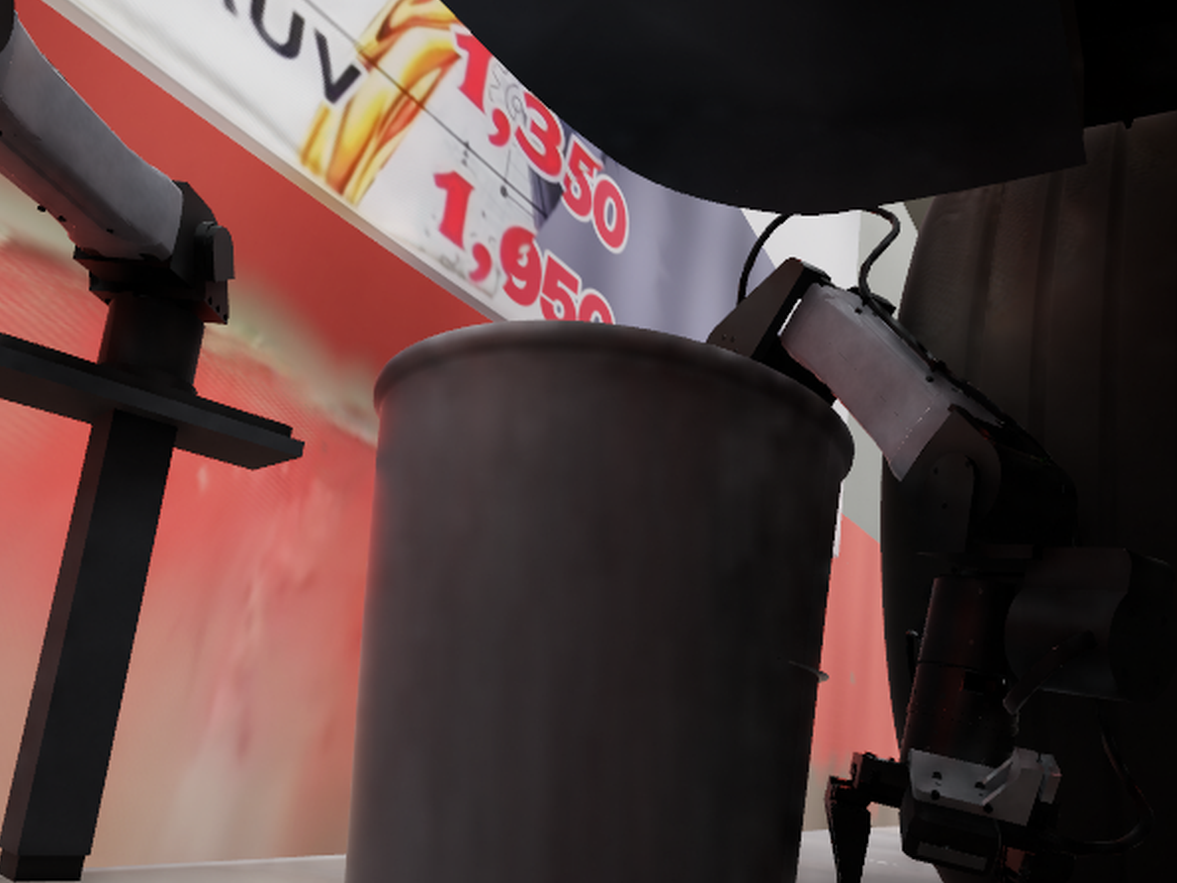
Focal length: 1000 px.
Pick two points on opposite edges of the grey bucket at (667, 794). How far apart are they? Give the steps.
Real size ≈ 25.1 cm
Edge pixels: (360, 649), (828, 677)
Apparent size = √((828 - 360)² + (677 - 649)²) = 469 px
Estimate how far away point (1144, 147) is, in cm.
72.7
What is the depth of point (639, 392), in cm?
46.9
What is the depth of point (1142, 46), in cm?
117.3
